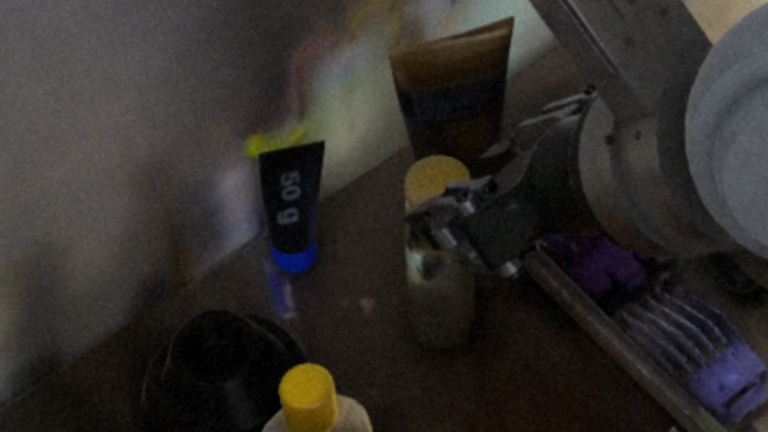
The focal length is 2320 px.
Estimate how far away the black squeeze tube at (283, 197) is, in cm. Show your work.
Actual size ≈ 2.7 cm
Edges: (262, 197), (318, 197)
Size in the image = 318 - 262 = 56 px
Depth = focal length × actual size / size in the image = 2320 × 2.7 / 56 = 111.9 cm
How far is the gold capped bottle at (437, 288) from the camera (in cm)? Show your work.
Actual size ≈ 3.2 cm
Edges: (407, 288), (474, 288)
Size in the image = 474 - 407 = 67 px
Depth = focal length × actual size / size in the image = 2320 × 3.2 / 67 = 110.8 cm
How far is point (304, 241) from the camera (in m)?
1.134
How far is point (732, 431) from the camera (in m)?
1.105
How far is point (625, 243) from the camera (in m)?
0.874
